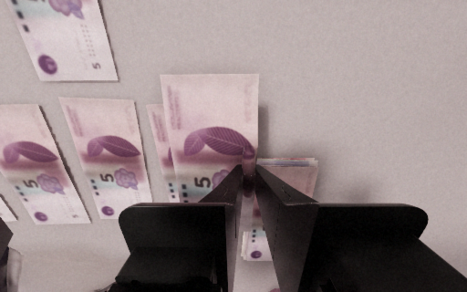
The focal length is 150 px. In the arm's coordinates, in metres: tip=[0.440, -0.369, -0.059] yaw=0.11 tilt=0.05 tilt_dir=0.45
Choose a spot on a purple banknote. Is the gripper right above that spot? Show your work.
Purple banknote: pixel (98, 129)
Where the gripper would land: (241, 151)
Gap right in the image ≈ -0.135 m
Gap up in the image ≈ 0.027 m
Image right, in the arm's axes = (cos(yaw), sin(yaw)) = (cos(0.11), sin(0.11)) = (0.994, 0.110)
Image up, in the arm's axes = (-sin(yaw), cos(yaw)) = (-0.110, 0.994)
Move = gap right · image right + gap up · image up = -0.135 · (0.994, 0.110) + 0.027 · (-0.110, 0.994) = (-0.137, 0.012) m
Target = tip + move = (0.440, -0.369) + (-0.137, 0.012) = (0.303, -0.357) m
Length of the move = √((-0.137)² + 0.012²) = 0.138 m
Lined up (within 0.02 m)? 0.138 ≥ 0.02, so no
